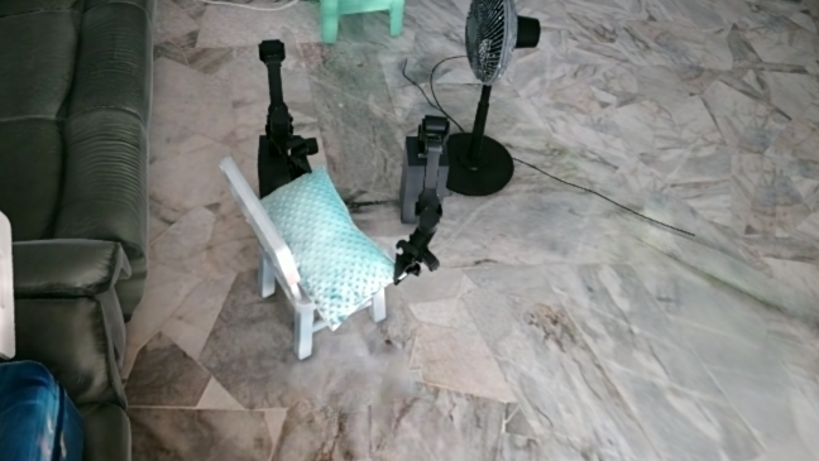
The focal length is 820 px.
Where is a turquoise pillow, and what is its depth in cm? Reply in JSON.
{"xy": [330, 238], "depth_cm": 231.7}
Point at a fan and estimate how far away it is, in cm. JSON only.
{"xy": [483, 153], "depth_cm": 322.8}
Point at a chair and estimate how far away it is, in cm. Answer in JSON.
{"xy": [260, 224], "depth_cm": 212.7}
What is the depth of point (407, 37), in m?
3.734
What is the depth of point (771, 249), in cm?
311.2
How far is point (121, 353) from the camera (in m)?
2.373
